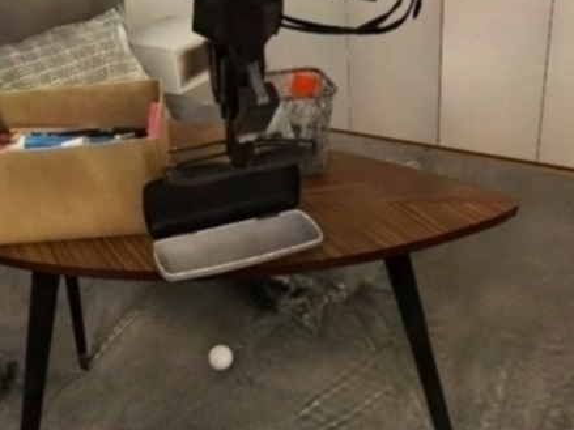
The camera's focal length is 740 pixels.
Quick check: how far is the mesh basket located at x=313, y=166 from pixel x=283, y=195? Answer: 11.1 cm.
Figure out whether the glasses located at x=196, y=174 or the mesh basket located at x=313, y=166 is nearer the camera. Answer: The glasses.
Depth of the brown cardboard box located at x=32, y=212 from the viewer? Answer: 73.4 cm.
